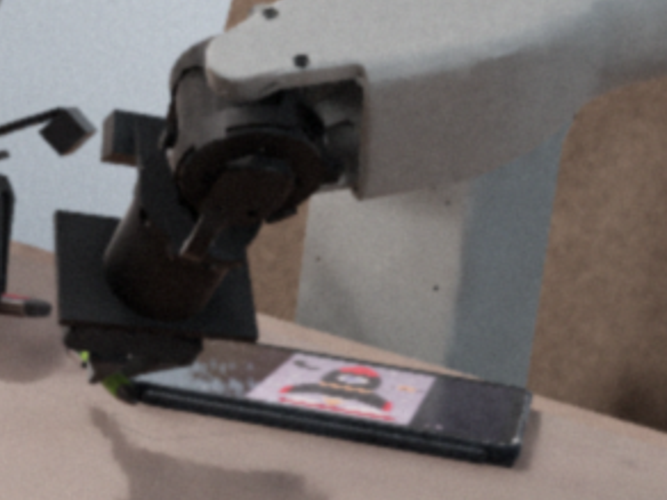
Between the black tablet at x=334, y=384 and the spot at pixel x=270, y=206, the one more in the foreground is the spot at pixel x=270, y=206.
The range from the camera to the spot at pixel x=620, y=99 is one thousand seven hundred three millimetres.
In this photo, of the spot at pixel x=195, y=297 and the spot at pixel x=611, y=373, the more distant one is the spot at pixel x=611, y=373.
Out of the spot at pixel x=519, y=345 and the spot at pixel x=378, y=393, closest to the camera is the spot at pixel x=378, y=393.
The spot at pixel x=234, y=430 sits seven hundred eighty-three millimetres from the camera.
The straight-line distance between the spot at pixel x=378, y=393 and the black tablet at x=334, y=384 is thirty-one millimetres.
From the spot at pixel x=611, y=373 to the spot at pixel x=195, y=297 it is one thousand one hundred fourteen millimetres.
